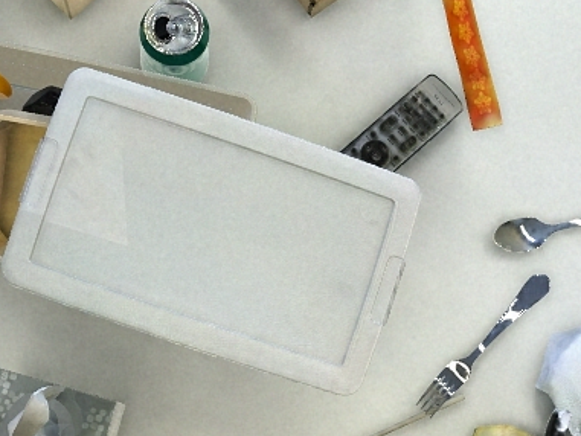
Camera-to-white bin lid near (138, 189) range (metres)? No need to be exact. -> 1.18m.
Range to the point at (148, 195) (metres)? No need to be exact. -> 1.18m.
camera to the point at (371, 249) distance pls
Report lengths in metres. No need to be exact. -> 1.19m.
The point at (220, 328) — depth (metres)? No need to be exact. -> 1.17m.
